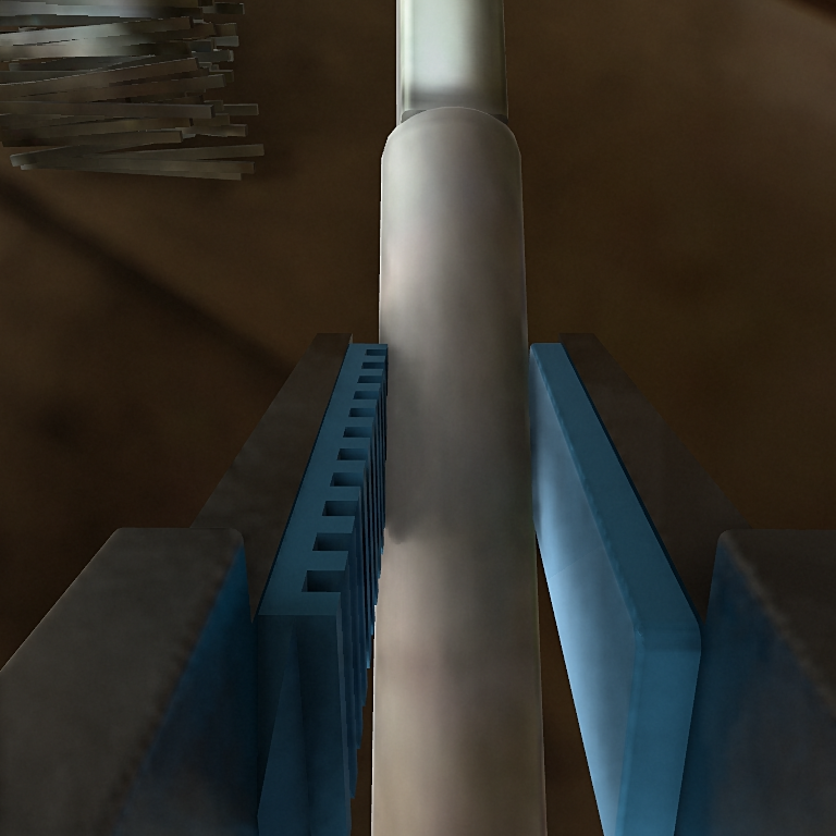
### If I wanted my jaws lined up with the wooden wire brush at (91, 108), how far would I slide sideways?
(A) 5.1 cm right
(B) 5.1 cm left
(B) 5.1 cm left

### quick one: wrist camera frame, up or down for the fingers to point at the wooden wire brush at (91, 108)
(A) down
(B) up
(B) up

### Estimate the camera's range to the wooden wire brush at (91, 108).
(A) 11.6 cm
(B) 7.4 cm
(A) 11.6 cm

